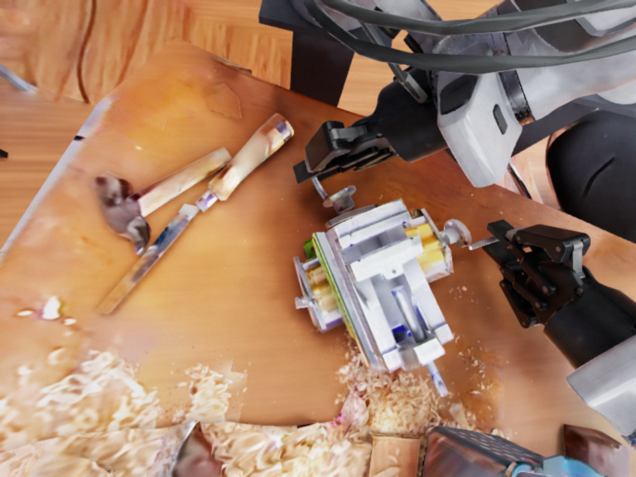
### Tell me: the wood chisel seen at (264, 140) or the spot at pixel (351, 31), which is nearer the camera?
The wood chisel seen at (264, 140).

### Tell me: the flat orange-brown pentagon seen at (219, 100) or the spot at pixel (328, 243), which is nearer the camera?
The spot at pixel (328, 243).

### Tell me: the spot at pixel (572, 347) or the spot at pixel (166, 228), which is nearer the camera?
The spot at pixel (572, 347).

### Tell me: the spot at pixel (344, 79) or the spot at pixel (103, 470), which is nearer the camera?
The spot at pixel (103, 470).

### From the flat orange-brown pentagon seen at (219, 100), how far is the spot at pixel (344, 79)?
308 mm.

### Depth of the spot at pixel (408, 138) from the viewer?
258 mm.

